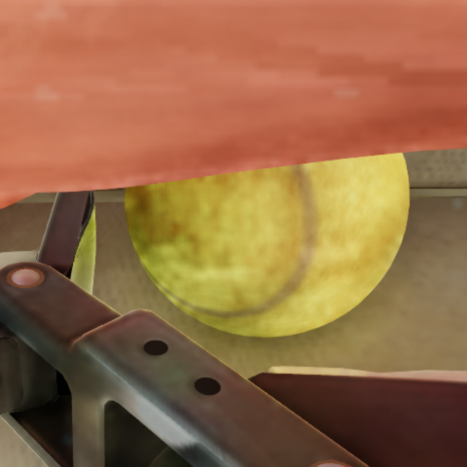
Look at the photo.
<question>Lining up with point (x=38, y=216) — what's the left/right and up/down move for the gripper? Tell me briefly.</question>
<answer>Roughly 2.5 inches to the left and 1.0 inches down.</answer>
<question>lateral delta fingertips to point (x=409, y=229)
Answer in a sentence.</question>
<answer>I'd say 1.5 inches to the right.</answer>
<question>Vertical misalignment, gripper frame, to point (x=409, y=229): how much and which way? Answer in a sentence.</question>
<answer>Offset is 0.8 inches down.</answer>
